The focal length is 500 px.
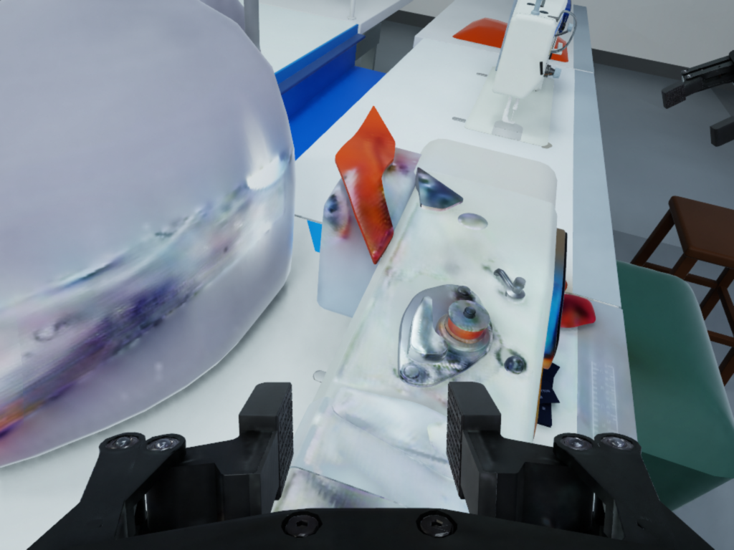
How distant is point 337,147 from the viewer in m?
0.916

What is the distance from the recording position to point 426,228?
0.336m

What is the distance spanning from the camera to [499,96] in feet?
4.051

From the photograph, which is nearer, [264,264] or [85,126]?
[85,126]

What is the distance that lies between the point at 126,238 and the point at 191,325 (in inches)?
3.99

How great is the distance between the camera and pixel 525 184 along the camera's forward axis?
1.324ft

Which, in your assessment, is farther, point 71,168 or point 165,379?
point 165,379

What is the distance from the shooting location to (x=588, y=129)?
3.705 ft

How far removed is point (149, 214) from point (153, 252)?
29 mm

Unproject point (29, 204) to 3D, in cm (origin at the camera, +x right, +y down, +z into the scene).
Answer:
(-21.5, -4.5, 31.6)

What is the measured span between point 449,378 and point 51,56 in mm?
336

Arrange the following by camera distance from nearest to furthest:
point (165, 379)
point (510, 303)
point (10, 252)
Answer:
point (510, 303)
point (10, 252)
point (165, 379)

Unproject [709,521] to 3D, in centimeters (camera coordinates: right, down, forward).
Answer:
(84.3, 60.8, 122.4)

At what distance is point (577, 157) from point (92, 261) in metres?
0.928

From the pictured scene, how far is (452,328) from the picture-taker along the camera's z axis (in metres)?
0.245

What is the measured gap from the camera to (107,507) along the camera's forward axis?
0.224 feet

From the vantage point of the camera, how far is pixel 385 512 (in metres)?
0.061
